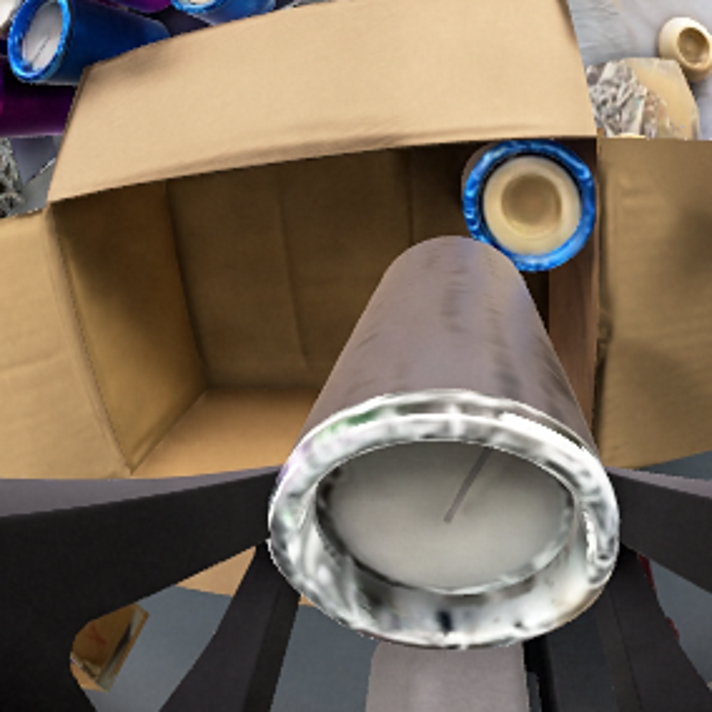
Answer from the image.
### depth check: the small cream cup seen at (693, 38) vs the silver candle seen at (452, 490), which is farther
the small cream cup

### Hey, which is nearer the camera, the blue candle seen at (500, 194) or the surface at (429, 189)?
the blue candle seen at (500, 194)

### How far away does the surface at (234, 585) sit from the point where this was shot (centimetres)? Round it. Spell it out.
twenty-seven centimetres

